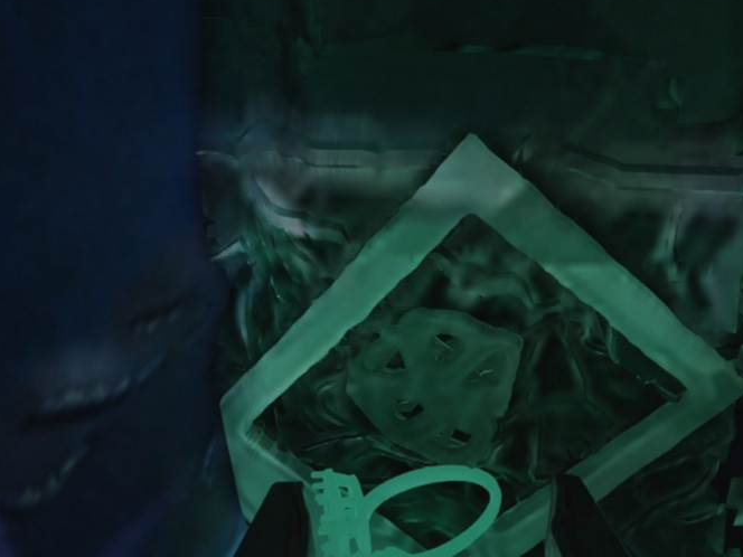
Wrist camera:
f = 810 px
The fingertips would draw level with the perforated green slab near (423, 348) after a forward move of 0.5 centimetres.
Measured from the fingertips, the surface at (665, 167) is 6.0 centimetres away.
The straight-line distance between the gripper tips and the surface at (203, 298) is 4.5 centimetres.
